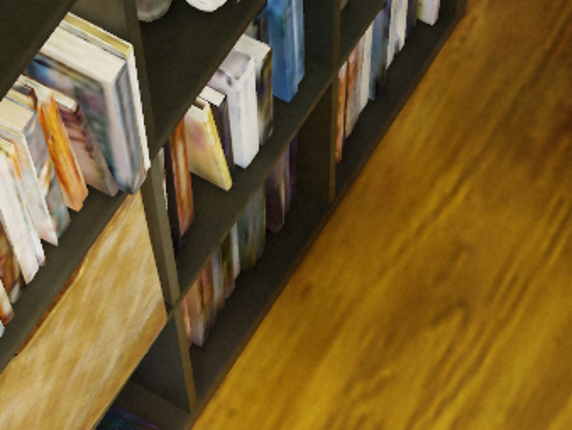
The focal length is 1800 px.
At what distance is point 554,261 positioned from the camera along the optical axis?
246.6 centimetres

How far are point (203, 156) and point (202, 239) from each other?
10.5 cm

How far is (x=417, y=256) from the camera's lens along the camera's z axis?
247.0cm

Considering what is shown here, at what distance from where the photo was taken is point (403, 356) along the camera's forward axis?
240.5 cm

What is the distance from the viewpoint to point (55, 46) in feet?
4.956

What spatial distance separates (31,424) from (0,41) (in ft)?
1.793

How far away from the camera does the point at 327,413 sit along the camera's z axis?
93.27 inches

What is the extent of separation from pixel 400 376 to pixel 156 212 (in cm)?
68.5

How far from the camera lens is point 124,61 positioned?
4.932 ft

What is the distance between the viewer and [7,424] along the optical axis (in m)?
1.713

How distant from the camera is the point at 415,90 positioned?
8.487 feet

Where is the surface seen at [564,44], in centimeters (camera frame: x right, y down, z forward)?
(39.8, -24.3, 261.9)

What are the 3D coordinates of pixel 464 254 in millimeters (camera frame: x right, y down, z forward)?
(243, 54, 2471)

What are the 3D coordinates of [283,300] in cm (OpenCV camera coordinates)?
(-0.3, 11.6, 244.2)

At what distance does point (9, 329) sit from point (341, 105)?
832mm

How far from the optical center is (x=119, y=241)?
174.5cm
